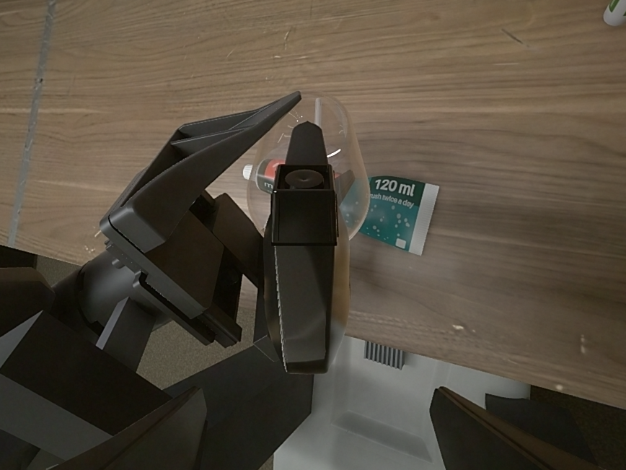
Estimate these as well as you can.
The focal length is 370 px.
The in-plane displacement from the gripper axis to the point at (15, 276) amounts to 15 centimeters left and 2 centimeters down.
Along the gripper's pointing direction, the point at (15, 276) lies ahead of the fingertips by 8 centimeters.
